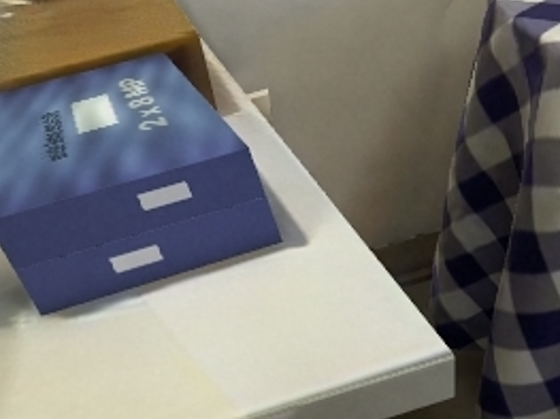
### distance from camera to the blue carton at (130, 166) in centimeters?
The blue carton at (130, 166) appears at a camera distance of 34.3 cm.

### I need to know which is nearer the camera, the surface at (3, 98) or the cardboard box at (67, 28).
Of the surface at (3, 98) and the cardboard box at (67, 28), the shallower in depth is the surface at (3, 98).

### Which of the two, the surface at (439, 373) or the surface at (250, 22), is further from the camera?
Given the surface at (439, 373) and the surface at (250, 22), the farther one from the lens is the surface at (250, 22).

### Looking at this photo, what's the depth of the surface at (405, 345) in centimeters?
The surface at (405, 345) sits 30.8 cm from the camera.

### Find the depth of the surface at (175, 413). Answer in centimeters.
The depth at the surface at (175, 413) is 28.7 cm.

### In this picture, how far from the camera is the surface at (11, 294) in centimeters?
The surface at (11, 294) has a depth from the camera of 36.5 cm.

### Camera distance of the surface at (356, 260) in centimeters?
The photo places the surface at (356, 260) at a depth of 36.0 cm.

